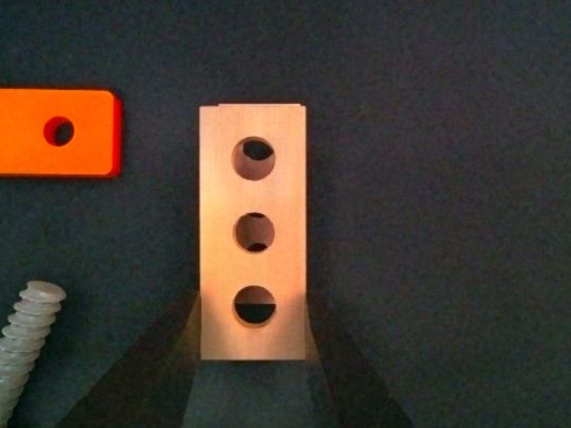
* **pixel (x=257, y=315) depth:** 12.0 cm.
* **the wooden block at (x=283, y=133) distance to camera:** 9.3 cm.
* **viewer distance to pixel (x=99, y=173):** 11.6 cm.
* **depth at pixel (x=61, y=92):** 11.8 cm.
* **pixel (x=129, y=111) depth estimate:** 12.5 cm.
